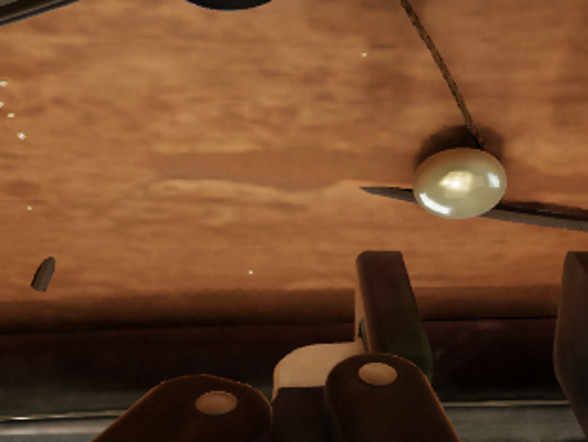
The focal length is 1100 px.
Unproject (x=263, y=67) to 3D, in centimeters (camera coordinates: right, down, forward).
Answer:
(-0.5, -2.6, 18.8)

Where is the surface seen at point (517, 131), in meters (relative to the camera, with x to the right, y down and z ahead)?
(0.041, -0.016, 0.197)

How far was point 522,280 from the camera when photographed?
0.224 meters

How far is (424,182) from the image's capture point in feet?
0.640

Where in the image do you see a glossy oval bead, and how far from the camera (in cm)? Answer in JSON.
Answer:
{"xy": [462, 186], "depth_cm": 19.3}

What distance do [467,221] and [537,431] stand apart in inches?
1.77

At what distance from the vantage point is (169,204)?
0.689ft

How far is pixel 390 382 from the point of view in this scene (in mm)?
122

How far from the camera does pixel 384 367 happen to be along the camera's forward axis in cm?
12.5

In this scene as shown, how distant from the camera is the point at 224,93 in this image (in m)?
0.192

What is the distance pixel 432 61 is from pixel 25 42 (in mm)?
68

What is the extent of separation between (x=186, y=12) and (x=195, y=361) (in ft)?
0.244

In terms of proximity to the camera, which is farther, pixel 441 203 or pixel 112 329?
pixel 112 329

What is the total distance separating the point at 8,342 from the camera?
0.230 m

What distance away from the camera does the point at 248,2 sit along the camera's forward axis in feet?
0.462

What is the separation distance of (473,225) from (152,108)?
67 mm

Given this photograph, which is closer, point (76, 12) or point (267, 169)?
point (76, 12)

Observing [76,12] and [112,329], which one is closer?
[76,12]
